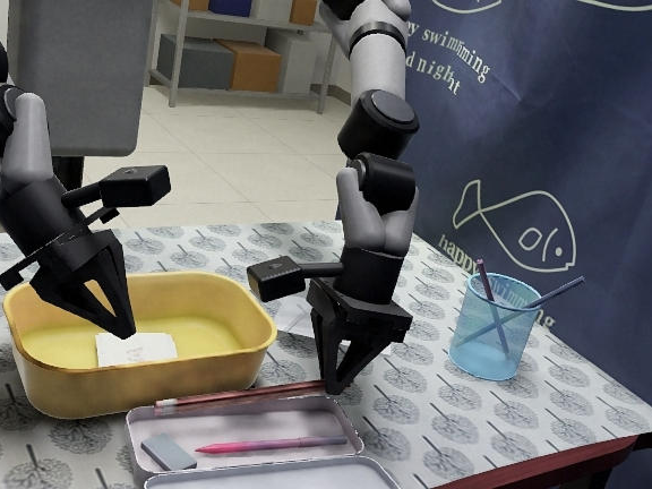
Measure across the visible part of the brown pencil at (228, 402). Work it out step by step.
Real span ≈ 15.9 cm
Edges: (154, 412), (324, 390)
Span in pixels = sqrt((324 - 154)^2 + (412 - 390)^2) = 171 px
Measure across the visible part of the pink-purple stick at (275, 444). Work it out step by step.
Real span ≈ 14.3 cm
Edges: (194, 450), (347, 439)
Span in pixels = sqrt((347 - 194)^2 + (450 - 439)^2) = 153 px
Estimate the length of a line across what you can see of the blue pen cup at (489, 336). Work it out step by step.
Real span ≈ 13.0 cm
Edges: (476, 377), (510, 277)
Span in pixels = sqrt((510 - 476)^2 + (377 - 277)^2) = 106 px
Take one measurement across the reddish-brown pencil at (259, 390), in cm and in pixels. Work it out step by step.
Real span ≈ 15.6 cm
Edges: (156, 405), (324, 382)
Span in pixels = sqrt((324 - 156)^2 + (405 - 382)^2) = 170 px
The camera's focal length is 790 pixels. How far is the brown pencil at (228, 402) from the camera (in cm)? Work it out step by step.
Distance from the camera = focal length * real span / span in pixels = 790 * 15.9 / 171 = 73.5 cm
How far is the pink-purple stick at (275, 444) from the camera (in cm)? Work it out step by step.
Distance from the camera = focal length * real span / span in pixels = 790 * 14.3 / 153 = 73.8 cm
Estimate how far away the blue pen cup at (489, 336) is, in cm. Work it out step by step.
Distance from the camera = focal length * real span / span in pixels = 790 * 13.0 / 106 = 96.9 cm
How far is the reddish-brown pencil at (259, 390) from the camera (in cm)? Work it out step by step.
Distance from the camera = focal length * real span / span in pixels = 790 * 15.6 / 170 = 72.5 cm
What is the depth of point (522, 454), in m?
0.797
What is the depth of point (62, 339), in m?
0.804
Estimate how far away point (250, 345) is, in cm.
83.0
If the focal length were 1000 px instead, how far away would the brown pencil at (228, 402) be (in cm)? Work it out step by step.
Distance from the camera = focal length * real span / span in pixels = 1000 * 15.9 / 171 = 93.0 cm
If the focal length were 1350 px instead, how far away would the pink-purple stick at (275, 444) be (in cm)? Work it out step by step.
Distance from the camera = focal length * real span / span in pixels = 1350 * 14.3 / 153 = 126.2 cm
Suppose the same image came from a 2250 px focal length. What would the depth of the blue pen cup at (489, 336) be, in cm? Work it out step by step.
Distance from the camera = focal length * real span / span in pixels = 2250 * 13.0 / 106 = 275.9 cm
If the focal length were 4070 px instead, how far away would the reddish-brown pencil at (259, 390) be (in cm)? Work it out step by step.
Distance from the camera = focal length * real span / span in pixels = 4070 * 15.6 / 170 = 373.5 cm
